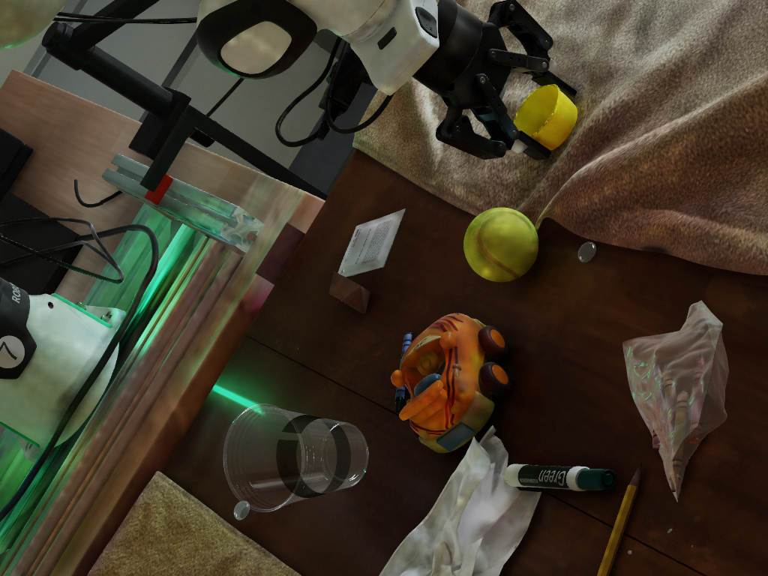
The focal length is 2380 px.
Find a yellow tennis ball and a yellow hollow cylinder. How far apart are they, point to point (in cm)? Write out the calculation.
Yellow tennis ball: at (508, 253), depth ≈ 201.4 cm
Yellow hollow cylinder: at (547, 106), depth ≈ 213.2 cm
Offset in the image plane ≈ 14.0 cm
Depth offset = 213.2 − 201.4 = 11.8 cm
Total distance = √(offset in the image plane² + depth offset²) = √(14.0² + 11.8²) = 18.3 cm
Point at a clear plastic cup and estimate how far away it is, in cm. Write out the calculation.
Pixel: (327, 446)
Edge pixels: (223, 448), (360, 480)
Span in pixels = √((360 − 223)² + (480 − 448)²) = 141 px
True span ≈ 13.0 cm
Distance = focal length × true span / span in pixels = 2380 × 13.0 / 141 = 219.4 cm
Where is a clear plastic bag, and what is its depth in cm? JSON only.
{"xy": [666, 392], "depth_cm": 172.8}
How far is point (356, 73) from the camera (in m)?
2.07
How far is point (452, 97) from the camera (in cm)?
204.6
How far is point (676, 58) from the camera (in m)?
2.01
